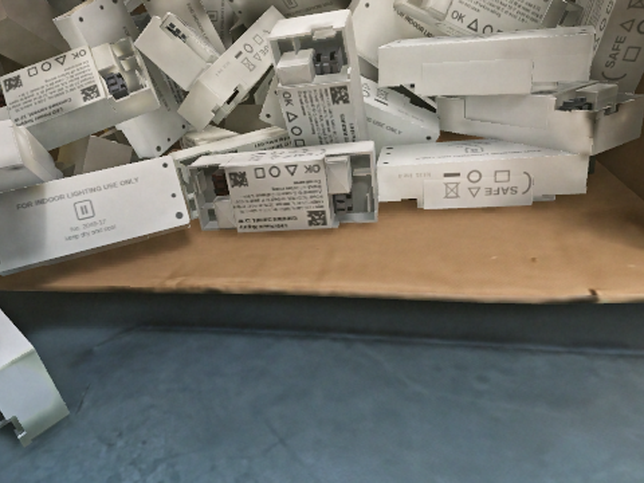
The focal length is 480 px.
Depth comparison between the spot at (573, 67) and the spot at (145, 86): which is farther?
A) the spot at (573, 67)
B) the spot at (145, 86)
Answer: B
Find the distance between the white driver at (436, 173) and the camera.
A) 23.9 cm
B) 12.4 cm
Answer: A
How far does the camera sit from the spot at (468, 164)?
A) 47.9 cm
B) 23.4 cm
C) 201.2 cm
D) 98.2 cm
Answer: B
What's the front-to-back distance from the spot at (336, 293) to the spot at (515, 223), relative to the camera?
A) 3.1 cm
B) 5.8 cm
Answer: A
